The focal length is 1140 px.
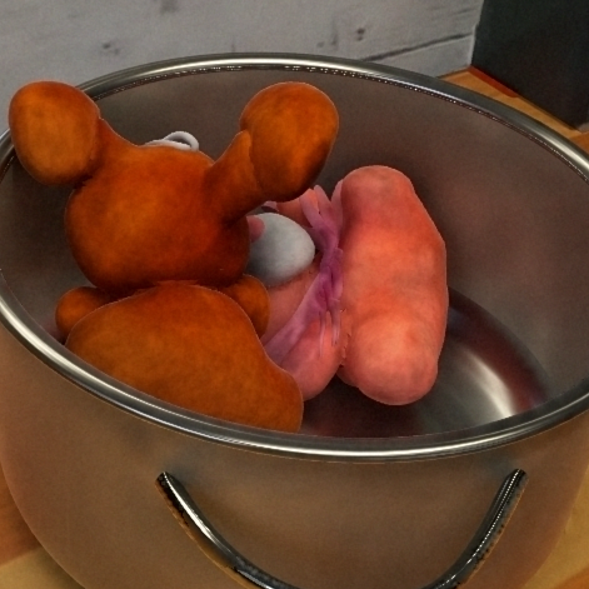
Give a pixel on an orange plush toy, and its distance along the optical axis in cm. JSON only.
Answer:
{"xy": [168, 324], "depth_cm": 20.6}

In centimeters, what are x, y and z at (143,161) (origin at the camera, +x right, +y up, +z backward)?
(-2.8, 2.5, -21.3)

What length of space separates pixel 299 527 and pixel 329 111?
7.5 cm

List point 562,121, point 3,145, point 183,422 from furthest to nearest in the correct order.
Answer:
point 562,121
point 3,145
point 183,422

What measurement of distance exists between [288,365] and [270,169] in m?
0.054

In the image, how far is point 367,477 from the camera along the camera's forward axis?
0.526ft

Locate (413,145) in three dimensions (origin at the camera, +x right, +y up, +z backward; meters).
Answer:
(0.026, 0.032, -0.251)

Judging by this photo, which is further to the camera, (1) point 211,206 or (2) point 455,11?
(2) point 455,11

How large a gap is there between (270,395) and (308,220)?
0.049 m

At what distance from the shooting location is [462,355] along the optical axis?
262mm

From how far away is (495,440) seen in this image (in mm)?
158

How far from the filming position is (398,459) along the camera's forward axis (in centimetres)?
15.4

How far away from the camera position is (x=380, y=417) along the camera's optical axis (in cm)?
24.8

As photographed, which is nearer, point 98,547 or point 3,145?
point 98,547

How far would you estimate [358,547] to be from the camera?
0.555 feet

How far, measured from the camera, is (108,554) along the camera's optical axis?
0.182 m

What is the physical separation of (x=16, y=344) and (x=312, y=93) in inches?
2.70

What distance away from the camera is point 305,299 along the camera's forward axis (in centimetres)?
24.6
